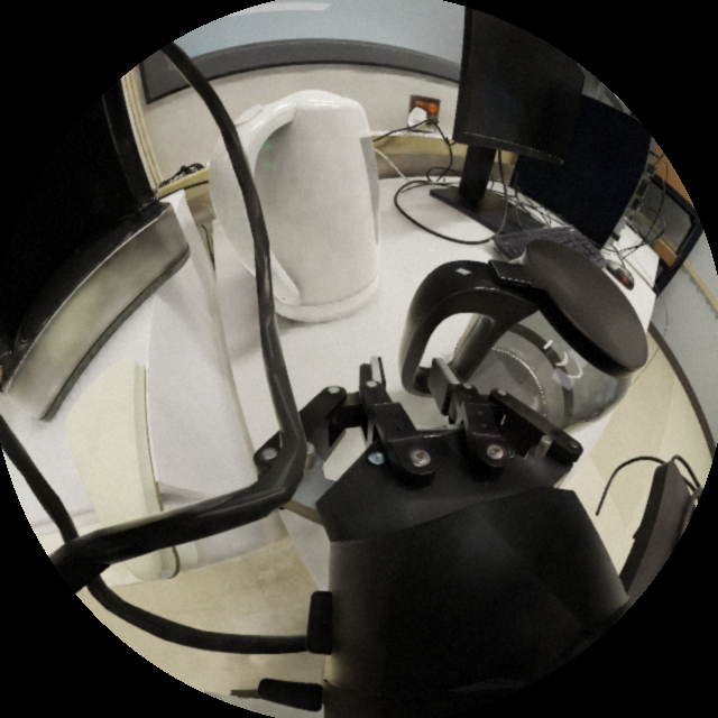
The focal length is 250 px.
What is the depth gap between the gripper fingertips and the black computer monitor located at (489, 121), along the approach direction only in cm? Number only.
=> 22.5
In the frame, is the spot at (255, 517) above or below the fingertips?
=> below
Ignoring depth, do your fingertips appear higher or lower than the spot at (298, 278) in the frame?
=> lower
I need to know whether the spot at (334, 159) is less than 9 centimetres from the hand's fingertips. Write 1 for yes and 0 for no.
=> 0
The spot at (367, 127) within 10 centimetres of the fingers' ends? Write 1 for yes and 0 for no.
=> 0
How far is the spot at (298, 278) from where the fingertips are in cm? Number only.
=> 14.5
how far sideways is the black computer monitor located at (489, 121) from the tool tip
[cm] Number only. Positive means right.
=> +17.6
